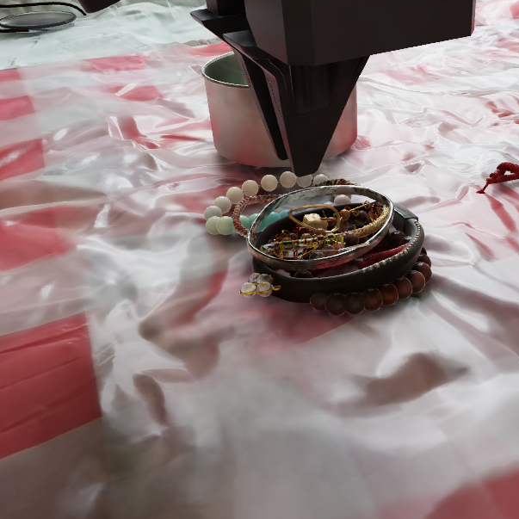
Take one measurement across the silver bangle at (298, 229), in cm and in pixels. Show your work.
Real size ≈ 6.6 cm
Edge pixels: (246, 236), (393, 218)
Apparent size = √((393 - 246)² + (236 - 218)²) = 148 px
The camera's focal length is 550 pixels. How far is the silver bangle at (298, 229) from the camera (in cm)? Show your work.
Distance = focal length × real size / apparent size = 550 × 6.6 / 148 = 24.5 cm
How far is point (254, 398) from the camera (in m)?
0.18
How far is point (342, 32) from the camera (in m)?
0.14
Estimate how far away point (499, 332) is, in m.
0.21
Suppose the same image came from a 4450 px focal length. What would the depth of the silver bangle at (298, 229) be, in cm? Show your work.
Distance = focal length × real size / apparent size = 4450 × 6.6 / 148 = 198.4 cm
